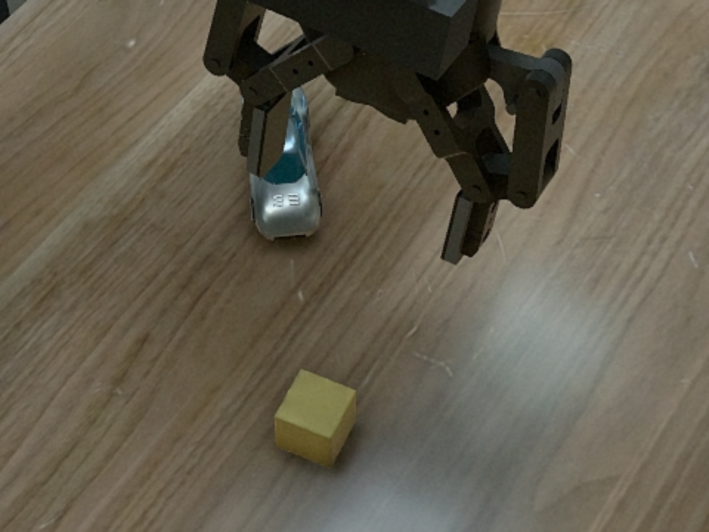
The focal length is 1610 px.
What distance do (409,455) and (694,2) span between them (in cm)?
31.1

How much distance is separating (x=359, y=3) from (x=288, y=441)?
0.226 meters

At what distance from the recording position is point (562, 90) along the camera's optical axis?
0.601 metres

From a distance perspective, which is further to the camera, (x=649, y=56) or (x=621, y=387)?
(x=649, y=56)

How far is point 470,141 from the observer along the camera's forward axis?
0.620 metres

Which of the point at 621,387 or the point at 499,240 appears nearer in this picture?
the point at 621,387

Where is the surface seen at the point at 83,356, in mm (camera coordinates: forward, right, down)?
(712, -120, 40)

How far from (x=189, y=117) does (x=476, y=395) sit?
0.207 m

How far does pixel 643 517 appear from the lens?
2.195 ft

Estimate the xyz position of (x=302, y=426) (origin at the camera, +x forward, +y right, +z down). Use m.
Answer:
(0.663, -0.022, 0.066)

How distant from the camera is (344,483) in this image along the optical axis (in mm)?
677

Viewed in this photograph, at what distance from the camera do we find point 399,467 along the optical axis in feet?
2.236

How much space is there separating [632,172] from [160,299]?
235 mm

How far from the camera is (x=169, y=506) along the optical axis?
0.670m

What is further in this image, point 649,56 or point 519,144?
point 649,56

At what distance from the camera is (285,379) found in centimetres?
70.7

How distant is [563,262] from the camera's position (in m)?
0.744
